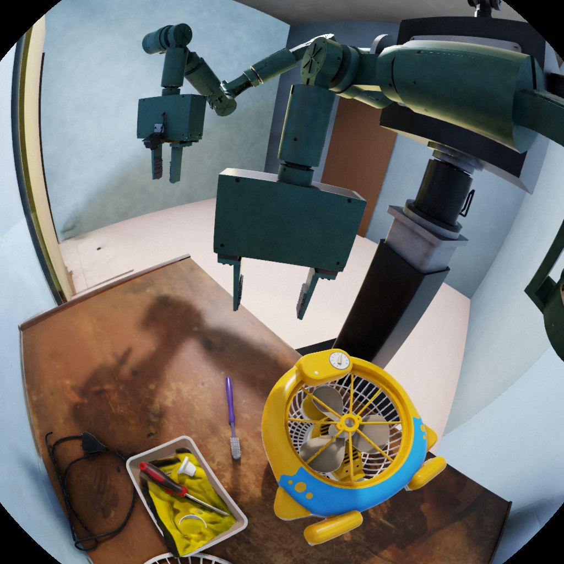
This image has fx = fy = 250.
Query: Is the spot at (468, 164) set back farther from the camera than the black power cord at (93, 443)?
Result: Yes
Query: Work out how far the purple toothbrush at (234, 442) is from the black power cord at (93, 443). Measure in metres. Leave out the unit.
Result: 0.238
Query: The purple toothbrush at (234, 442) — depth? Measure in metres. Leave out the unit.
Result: 0.328
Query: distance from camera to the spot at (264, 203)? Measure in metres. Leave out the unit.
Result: 0.233
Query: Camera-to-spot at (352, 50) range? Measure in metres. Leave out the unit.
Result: 0.151
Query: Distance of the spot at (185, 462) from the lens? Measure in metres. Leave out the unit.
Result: 0.264
